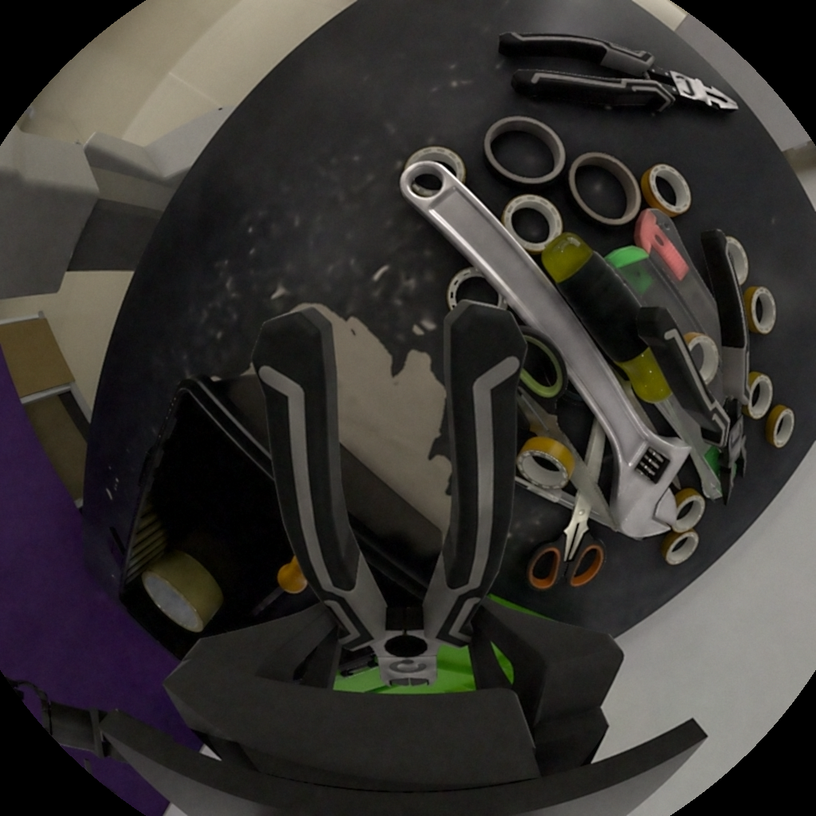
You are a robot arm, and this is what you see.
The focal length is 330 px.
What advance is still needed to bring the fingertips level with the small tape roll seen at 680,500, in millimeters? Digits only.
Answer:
70
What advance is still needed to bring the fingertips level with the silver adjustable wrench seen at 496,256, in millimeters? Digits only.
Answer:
48
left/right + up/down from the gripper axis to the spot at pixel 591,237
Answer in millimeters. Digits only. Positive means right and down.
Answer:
115, -184
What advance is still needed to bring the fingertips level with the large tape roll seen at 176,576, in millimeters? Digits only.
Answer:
137
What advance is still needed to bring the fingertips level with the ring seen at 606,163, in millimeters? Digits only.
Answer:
32
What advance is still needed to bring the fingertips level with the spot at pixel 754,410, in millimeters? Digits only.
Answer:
47
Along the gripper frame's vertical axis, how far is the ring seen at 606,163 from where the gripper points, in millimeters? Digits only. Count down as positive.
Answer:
-233
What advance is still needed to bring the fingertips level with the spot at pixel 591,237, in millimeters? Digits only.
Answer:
53
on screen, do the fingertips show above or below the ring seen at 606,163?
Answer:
below
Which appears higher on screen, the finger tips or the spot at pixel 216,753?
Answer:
the finger tips
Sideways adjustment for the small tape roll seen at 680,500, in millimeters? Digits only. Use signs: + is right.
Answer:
213
